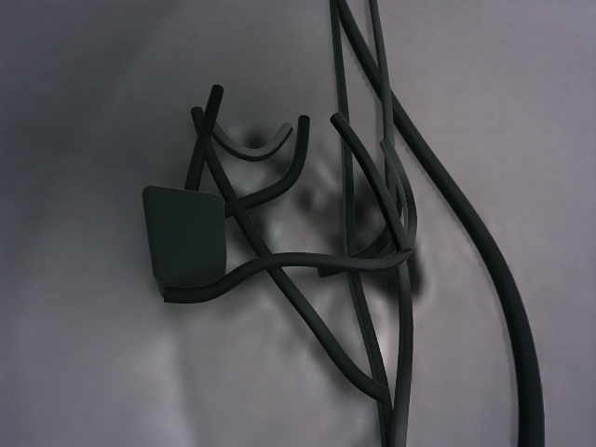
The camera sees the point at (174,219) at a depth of 16.3 centimeters.
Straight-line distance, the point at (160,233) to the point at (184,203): 1.7 centimeters.
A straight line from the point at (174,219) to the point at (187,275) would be 2.5 centimeters long.
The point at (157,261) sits 15.3 centimeters from the camera.
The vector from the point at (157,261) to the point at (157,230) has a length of 1.4 centimeters.
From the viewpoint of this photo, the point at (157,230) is 16.0 centimeters away.
